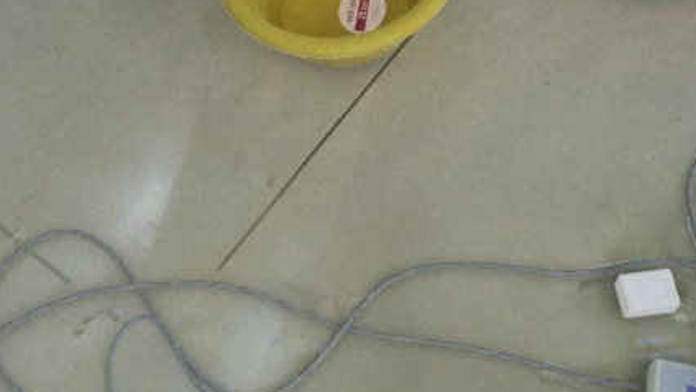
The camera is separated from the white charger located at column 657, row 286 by 0.94 m.
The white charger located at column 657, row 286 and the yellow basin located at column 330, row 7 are 0.54 m apart.
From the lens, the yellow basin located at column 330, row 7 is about 1.17 m away.
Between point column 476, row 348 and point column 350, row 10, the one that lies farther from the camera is point column 350, row 10.
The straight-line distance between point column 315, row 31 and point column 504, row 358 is 0.49 m.
